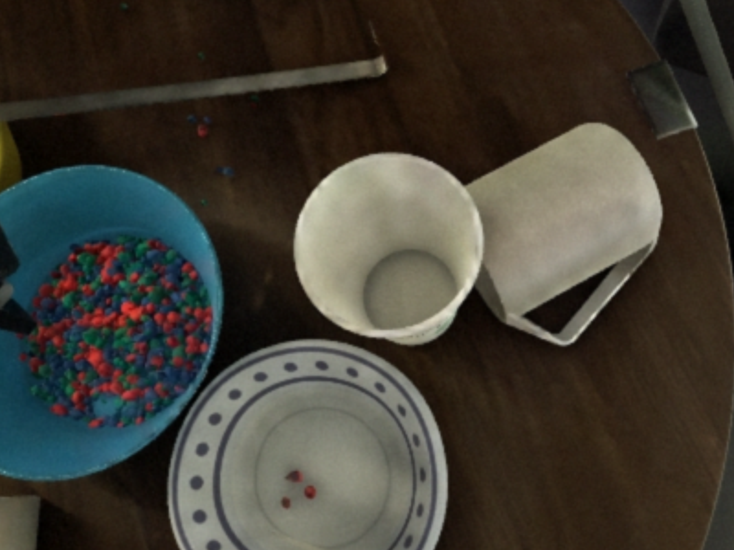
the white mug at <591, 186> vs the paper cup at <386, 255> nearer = the white mug
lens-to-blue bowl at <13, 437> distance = 15.3 inches
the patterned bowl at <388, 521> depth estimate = 15.1 inches
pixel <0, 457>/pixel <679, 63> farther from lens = pixel <679, 63>
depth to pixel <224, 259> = 17.5 inches
